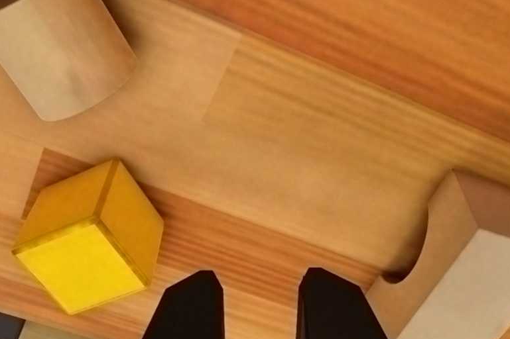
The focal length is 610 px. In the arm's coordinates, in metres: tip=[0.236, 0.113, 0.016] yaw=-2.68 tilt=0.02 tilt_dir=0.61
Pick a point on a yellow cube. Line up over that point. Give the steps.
Yellow cube: pixel (108, 249)
Going straight down, the gripper lands at: (262, 133)
Error right in the picture ≈ -0.043 m
Error up in the picture ≈ -0.019 m
Picture right, in the arm's axes = (cos(yaw), sin(yaw)) = (cos(-2.68), sin(-2.68)) = (-0.895, -0.445)
Picture up, in the arm's axes = (-sin(yaw), cos(yaw)) = (0.445, -0.895)
Move = error right · picture right + error up · picture up = -0.043 · (-0.895, -0.445) + (-0.019) · (0.445, -0.895) = (0.030, 0.036) m
Target = tip + move = (0.236, 0.113) + (0.030, 0.036) = (0.266, 0.149) m
Length of the move = √(0.030² + 0.036²) = 0.047 m
Lined up already (within 0.02 m)? 0.047 ≥ 0.02, so no
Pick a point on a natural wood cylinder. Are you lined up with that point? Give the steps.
Natural wood cylinder: pixel (56, 4)
Going straight down, the gripper lands at: (262, 133)
Error right in the picture ≈ -0.047 m
Error up in the picture ≈ 0.049 m
Picture right, in the arm's axes = (cos(yaw), sin(yaw)) = (cos(-2.68), sin(-2.68)) = (-0.895, -0.445)
Picture up, in the arm's axes = (-sin(yaw), cos(yaw)) = (0.445, -0.895)
Move = error right · picture right + error up · picture up = -0.047 · (-0.895, -0.445) + 0.049 · (0.445, -0.895) = (0.064, -0.023) m
Target = tip + move = (0.236, 0.113) + (0.064, -0.023) = (0.300, 0.090) m
Length of the move = √(0.064² + (-0.023)²) = 0.068 m
Lined up (within 0.02 m)? 0.068 ≥ 0.02, so no
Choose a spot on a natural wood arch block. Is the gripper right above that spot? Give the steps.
Natural wood arch block: pixel (478, 273)
Going straight down, the gripper lands at: (262, 133)
Error right in the picture ≈ 0.061 m
Error up in the picture ≈ -0.028 m
Picture right, in the arm's axes = (cos(yaw), sin(yaw)) = (cos(-2.68), sin(-2.68)) = (-0.895, -0.445)
Picture up, in the arm's axes = (-sin(yaw), cos(yaw)) = (0.445, -0.895)
Move = error right · picture right + error up · picture up = 0.061 · (-0.895, -0.445) + (-0.028) · (0.445, -0.895) = (-0.067, -0.002) m
Target = tip + move = (0.236, 0.113) + (-0.067, -0.002) = (0.169, 0.111) m
Length of the move = √((-0.067)² + (-0.002)²) = 0.067 m
Lined up (within 0.02 m)? 0.067 ≥ 0.02, so no
